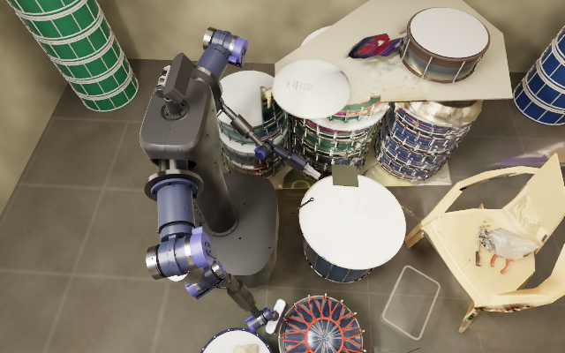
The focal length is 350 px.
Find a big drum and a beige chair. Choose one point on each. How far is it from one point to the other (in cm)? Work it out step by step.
Big drum: pixel (349, 238), depth ≈ 172.9 cm
Beige chair: pixel (540, 200), depth ≈ 162.9 cm
Gap in the image plane ≈ 90.2 cm
Depth gap = 172.9 − 162.9 = 10.0 cm
Distance = √(gap in the image plane² + depth gap²) = √(90.2² + 10.0²) = 90.8 cm
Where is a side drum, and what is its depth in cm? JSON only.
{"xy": [433, 59], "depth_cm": 164.3}
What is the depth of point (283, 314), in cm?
166.3
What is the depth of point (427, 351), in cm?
189.5
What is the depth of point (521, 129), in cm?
264.6
